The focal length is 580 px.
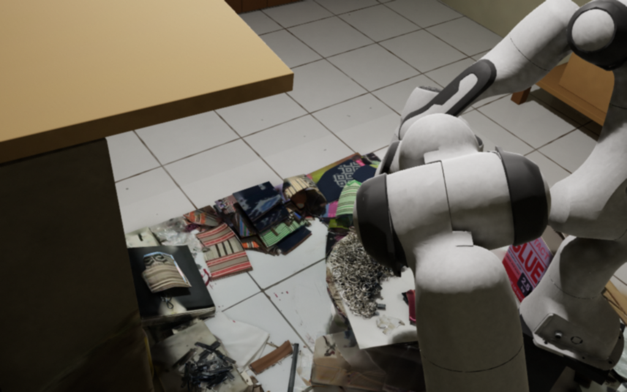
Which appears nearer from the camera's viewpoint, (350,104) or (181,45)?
(181,45)

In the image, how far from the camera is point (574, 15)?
38.53 inches

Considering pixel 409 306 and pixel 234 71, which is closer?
pixel 234 71

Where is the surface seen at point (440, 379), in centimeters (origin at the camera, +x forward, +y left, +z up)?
(60.3, -13.3, -19.1)

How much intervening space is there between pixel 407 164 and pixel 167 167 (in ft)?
4.37

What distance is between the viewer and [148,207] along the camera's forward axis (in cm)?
176.5

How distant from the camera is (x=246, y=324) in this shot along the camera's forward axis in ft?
4.84

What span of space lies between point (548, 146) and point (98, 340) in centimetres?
180.8

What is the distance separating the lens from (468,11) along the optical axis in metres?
2.95

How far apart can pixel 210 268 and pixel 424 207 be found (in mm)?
1086

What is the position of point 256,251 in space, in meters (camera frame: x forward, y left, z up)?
(1.674, 0.166, -0.161)

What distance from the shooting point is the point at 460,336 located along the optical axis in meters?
0.57

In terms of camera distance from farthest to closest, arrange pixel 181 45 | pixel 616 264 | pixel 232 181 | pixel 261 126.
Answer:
pixel 261 126 → pixel 232 181 → pixel 616 264 → pixel 181 45

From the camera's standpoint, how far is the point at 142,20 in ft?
2.90

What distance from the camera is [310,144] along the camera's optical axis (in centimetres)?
206.5

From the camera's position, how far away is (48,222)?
0.74 metres

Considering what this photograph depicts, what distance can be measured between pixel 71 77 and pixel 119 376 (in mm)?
564

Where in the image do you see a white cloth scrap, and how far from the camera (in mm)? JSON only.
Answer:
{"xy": [252, 339], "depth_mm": 1433}
